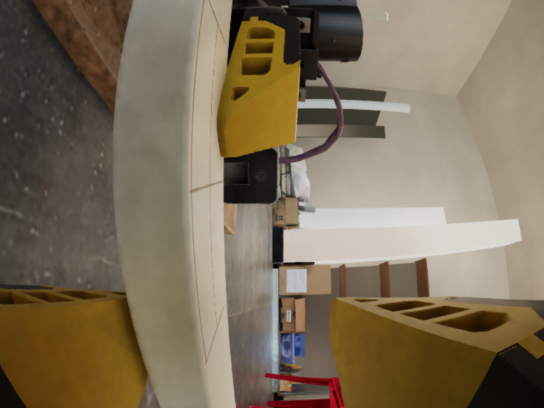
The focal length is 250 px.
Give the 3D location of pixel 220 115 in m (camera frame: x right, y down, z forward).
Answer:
(-0.015, -0.026, 0.071)

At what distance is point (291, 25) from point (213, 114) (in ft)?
0.201

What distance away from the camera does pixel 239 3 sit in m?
0.181

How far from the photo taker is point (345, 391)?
5.4 cm

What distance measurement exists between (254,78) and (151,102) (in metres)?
0.042

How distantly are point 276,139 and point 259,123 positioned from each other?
0.013 m

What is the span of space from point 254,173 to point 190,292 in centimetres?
12.4

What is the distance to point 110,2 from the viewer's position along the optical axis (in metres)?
0.116

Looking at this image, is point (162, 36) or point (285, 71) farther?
point (285, 71)

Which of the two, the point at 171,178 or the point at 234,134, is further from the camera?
the point at 234,134

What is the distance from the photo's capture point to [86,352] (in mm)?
36

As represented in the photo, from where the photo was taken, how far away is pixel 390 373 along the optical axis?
0.111 feet

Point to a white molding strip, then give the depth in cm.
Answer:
(182, 66), 4.4 cm

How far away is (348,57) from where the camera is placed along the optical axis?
0.620ft

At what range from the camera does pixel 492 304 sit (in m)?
0.032

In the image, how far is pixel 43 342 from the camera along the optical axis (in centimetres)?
2.6

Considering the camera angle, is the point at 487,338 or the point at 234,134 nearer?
the point at 487,338

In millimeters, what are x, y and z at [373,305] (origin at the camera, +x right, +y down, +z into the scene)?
(23, 23, 52)
